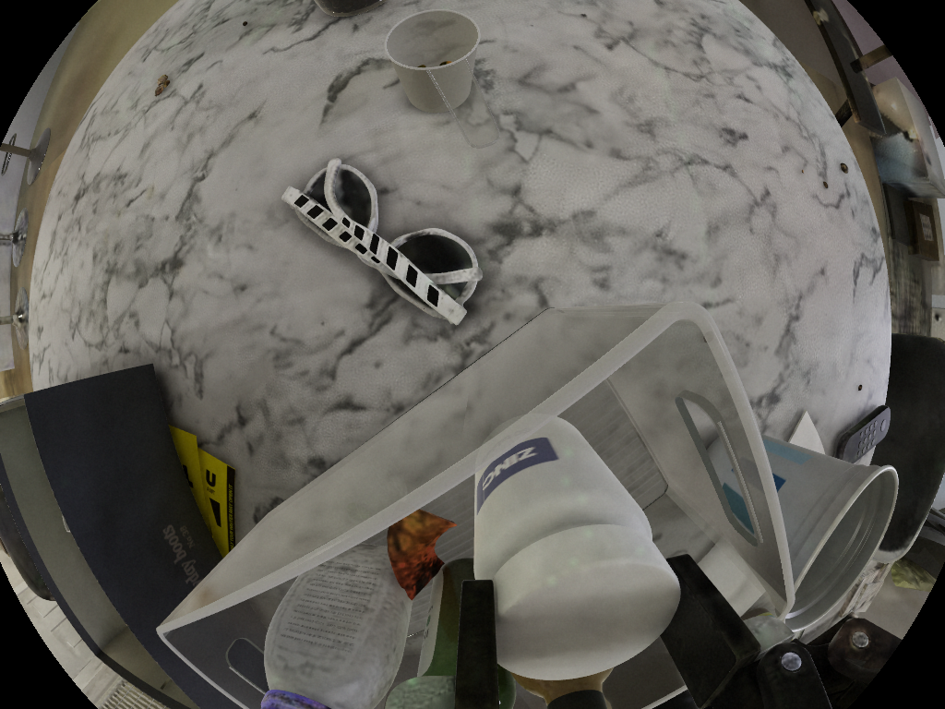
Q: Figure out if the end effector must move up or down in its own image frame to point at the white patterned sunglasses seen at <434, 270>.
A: up
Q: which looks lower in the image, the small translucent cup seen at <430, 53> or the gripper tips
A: the gripper tips
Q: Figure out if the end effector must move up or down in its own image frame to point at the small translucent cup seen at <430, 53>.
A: up
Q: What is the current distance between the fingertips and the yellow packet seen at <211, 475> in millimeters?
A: 258 mm
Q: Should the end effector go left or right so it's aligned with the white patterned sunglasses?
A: left
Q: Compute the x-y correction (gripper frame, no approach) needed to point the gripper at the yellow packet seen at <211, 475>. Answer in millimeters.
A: left by 220 mm, down by 46 mm
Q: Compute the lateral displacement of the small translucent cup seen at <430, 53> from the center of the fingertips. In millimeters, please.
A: left by 51 mm
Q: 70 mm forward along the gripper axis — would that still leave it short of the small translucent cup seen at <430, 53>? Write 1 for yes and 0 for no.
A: 1
